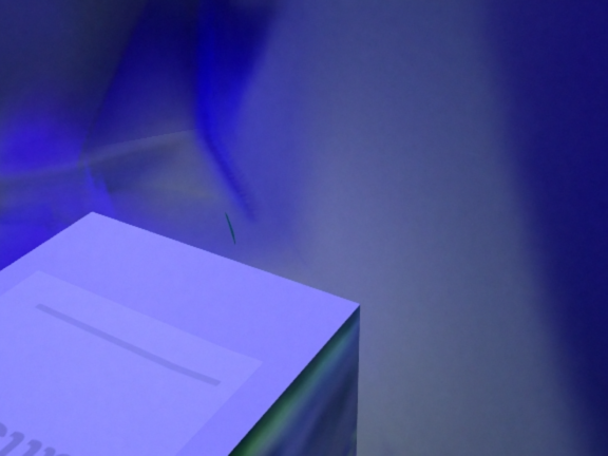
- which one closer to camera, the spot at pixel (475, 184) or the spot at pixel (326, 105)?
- The spot at pixel (475, 184), I think.
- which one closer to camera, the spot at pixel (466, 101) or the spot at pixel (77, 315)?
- The spot at pixel (77, 315), I think.
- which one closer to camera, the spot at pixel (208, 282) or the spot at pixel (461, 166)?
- The spot at pixel (208, 282), I think.
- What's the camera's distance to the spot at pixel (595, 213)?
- The spot at pixel (595, 213) sits about 17.7 cm away.
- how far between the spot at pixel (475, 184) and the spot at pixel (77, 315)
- Just about 12.1 cm.
